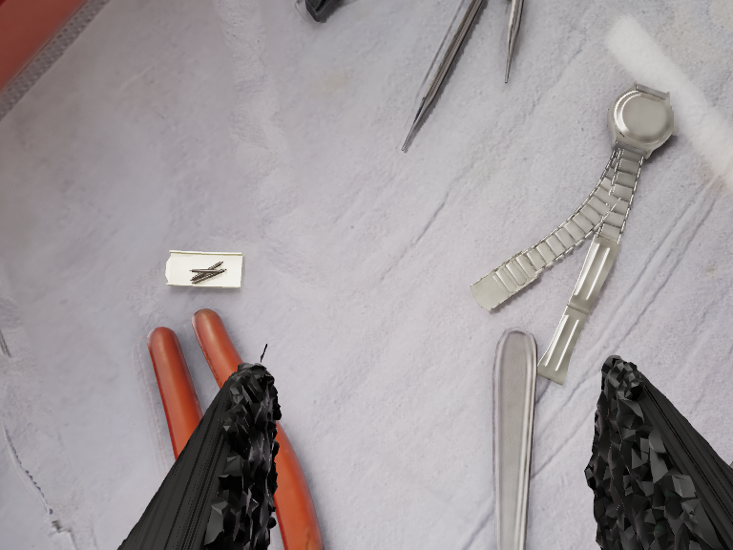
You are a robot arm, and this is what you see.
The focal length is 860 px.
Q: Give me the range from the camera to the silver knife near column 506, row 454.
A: 32.5 cm
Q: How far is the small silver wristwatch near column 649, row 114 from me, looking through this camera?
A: 35.1 cm
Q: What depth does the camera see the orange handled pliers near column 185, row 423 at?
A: 32.0 cm
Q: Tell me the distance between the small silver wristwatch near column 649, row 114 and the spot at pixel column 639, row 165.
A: 2.1 cm
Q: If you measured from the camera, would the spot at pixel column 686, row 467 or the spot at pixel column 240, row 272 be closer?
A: the spot at pixel column 686, row 467
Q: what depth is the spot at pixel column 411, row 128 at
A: 35.4 cm
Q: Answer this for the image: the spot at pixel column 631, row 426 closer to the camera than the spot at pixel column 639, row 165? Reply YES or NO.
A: YES
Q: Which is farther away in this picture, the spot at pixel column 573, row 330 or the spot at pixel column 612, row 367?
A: the spot at pixel column 573, row 330
